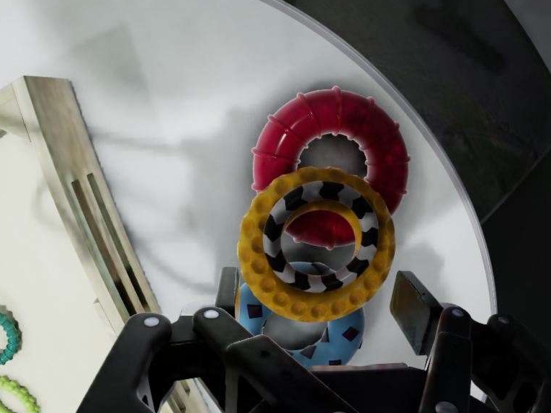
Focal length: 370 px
The red ring near [336, 118], left of the hand or right of it? Reply in plain English.
Looks like right.
The point at [181, 17], left of the hand or right of it? Reply in plain English.
Looks like left.
The point at [6, 222], left of the hand or right of it? Reply in plain English.
Looks like left.
Looking at the wrist camera feed, what's the up/down separation between the red ring near [336, 118] and the gripper's pointing line? Reply in plain English.
Shift 72 mm up to line up.
How far ahead of your fingertips is the red ring near [336, 118], counting only the way the gripper faces? Reply in plain English.
Close to 47 mm.
